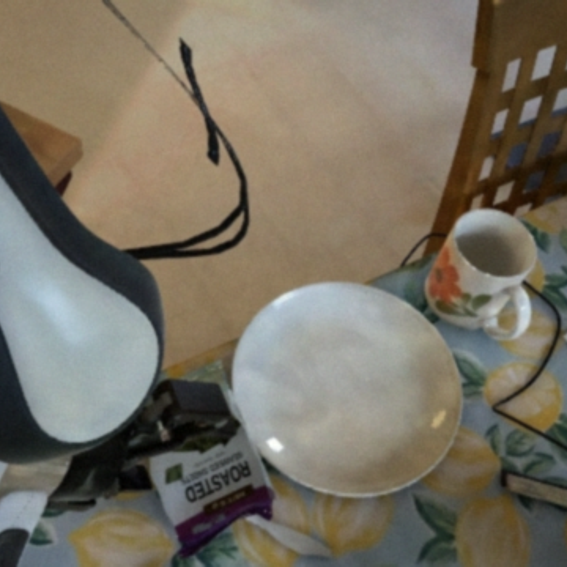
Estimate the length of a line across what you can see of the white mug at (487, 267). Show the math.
Actual size ~ 12.3 cm
Edge pixels: (469, 328), (505, 212)
Size in pixels = sqrt((505 - 469)**2 + (328 - 212)**2) = 121 px
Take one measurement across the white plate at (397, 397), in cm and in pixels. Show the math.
Actual size ~ 21.6 cm
Edge pixels: (302, 286), (395, 491)
Size in pixels = sqrt((395 - 302)**2 + (491 - 286)**2) = 225 px
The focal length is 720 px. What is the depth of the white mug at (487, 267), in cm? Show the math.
Depth = focal length * actual size / size in pixels = 720 * 12.3 / 121 = 73.2 cm
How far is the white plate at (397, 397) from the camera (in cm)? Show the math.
Depth = focal length * actual size / size in pixels = 720 * 21.6 / 225 = 69.1 cm
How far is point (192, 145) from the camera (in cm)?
187.1
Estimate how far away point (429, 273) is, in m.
0.79
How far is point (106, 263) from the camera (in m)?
0.28
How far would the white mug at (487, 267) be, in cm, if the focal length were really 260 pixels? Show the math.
Depth = focal length * actual size / size in pixels = 260 * 12.3 / 121 = 26.4 cm
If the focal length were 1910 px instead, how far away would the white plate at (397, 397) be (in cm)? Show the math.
Depth = focal length * actual size / size in pixels = 1910 * 21.6 / 225 = 183.4 cm
